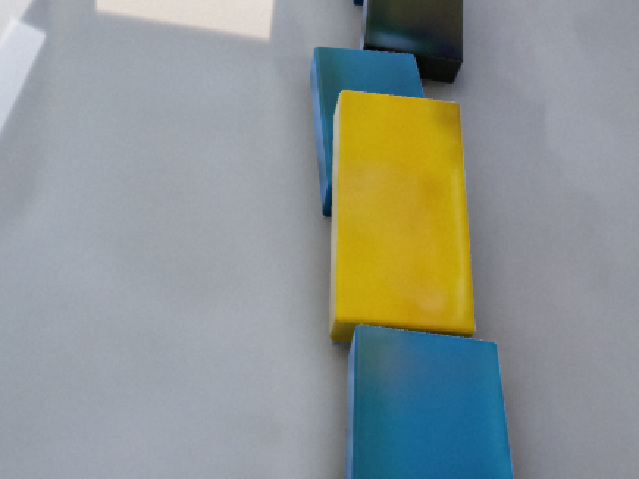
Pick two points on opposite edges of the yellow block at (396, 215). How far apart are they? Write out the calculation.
True span ~ 2.2 cm
Endpoints: (331, 215), (466, 215)
Span in the image = 466 - 331 = 135 px
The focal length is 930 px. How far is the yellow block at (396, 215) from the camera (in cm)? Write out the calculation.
Depth = focal length * true span / span in the image = 930 * 2.2 / 135 = 15.2 cm
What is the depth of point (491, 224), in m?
0.17
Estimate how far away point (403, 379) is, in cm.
12.9
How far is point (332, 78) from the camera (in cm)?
18.2
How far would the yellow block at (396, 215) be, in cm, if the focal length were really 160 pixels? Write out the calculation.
Depth = focal length * true span / span in the image = 160 * 2.2 / 135 = 2.6 cm
